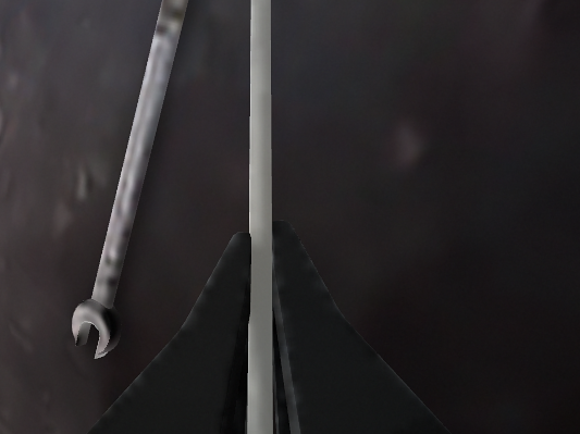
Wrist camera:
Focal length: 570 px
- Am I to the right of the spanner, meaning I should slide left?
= Yes
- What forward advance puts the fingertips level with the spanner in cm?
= 4.8
